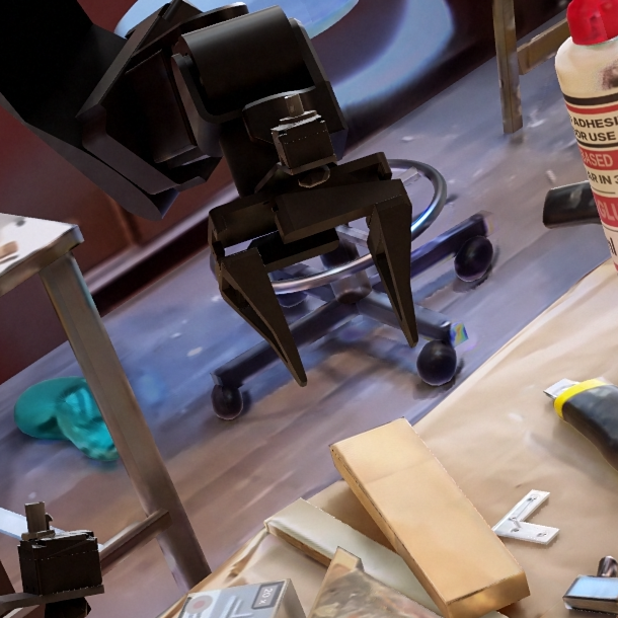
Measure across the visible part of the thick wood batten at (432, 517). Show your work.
Physical size ≈ 4.7 cm
Edges: (393, 546), (464, 494)
Size in pixels = √((464 − 393)² + (546 − 494)²) = 88 px
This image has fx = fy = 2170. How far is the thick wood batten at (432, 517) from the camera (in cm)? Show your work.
Depth = focal length × physical size / size in pixels = 2170 × 4.7 / 88 = 115.9 cm
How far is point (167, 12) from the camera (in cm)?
140.7
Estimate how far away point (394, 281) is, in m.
1.185
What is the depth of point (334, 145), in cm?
121.4
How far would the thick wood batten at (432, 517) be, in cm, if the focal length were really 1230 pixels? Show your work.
Depth = focal length × physical size / size in pixels = 1230 × 4.7 / 88 = 65.7 cm
